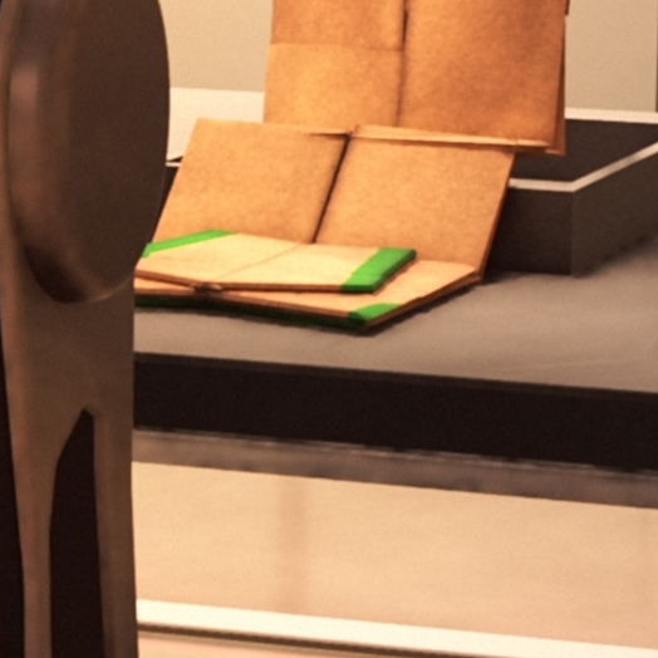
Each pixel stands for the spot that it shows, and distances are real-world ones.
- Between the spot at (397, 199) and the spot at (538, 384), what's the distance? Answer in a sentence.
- It comes to 0.26m.
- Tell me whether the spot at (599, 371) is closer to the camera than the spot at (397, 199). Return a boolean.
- True
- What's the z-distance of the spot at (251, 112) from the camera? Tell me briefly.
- Maybe 2.06m.
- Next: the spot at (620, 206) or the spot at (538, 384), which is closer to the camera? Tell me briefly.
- The spot at (538, 384), I think.
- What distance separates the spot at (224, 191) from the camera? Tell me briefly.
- Approximately 1.48m.
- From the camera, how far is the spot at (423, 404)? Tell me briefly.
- Roughly 1.22m from the viewpoint.
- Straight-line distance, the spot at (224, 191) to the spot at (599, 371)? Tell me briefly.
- ~0.30m
